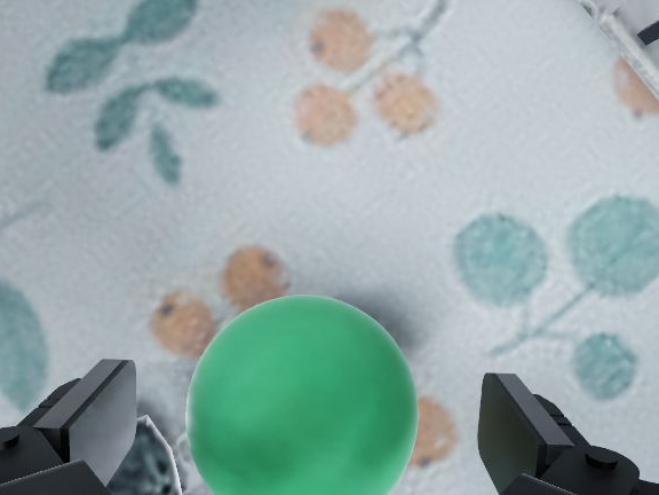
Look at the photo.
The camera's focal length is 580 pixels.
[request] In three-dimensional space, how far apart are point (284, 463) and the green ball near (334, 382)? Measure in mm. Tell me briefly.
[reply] 20mm
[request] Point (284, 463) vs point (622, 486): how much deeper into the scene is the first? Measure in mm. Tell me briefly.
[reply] Just about 35mm.
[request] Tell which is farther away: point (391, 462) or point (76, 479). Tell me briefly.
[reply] I think point (391, 462).
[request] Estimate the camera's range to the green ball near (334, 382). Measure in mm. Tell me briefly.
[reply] Roughly 131mm from the viewpoint.
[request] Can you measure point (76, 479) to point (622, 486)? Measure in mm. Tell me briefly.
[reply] Best guess: 82mm.
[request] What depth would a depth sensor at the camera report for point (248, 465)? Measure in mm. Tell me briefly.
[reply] Point (248, 465) sits about 129mm away.
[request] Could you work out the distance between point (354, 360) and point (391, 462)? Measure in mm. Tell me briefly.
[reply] Somewhere around 26mm.
